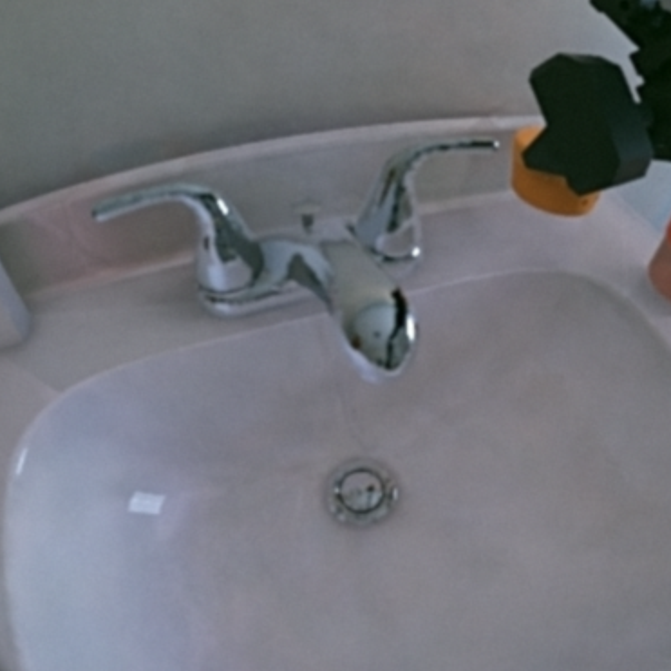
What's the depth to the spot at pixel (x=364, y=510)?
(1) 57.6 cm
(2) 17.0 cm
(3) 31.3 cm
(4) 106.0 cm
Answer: (3)
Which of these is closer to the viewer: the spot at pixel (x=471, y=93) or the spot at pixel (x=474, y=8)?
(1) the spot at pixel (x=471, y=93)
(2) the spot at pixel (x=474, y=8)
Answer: (2)
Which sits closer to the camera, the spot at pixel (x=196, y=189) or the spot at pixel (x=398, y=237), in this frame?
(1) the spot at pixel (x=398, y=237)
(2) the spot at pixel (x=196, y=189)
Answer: (2)
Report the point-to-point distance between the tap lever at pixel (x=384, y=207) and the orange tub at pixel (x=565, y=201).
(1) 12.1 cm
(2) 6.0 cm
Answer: (1)
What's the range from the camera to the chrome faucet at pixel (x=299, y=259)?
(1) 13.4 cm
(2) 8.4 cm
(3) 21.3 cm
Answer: (3)
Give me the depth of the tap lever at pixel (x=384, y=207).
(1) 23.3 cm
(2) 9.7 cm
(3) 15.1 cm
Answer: (1)
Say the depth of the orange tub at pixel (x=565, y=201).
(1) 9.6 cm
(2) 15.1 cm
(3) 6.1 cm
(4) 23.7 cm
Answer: (4)
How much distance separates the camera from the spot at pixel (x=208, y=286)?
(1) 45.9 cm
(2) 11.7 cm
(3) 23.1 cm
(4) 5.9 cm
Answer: (3)
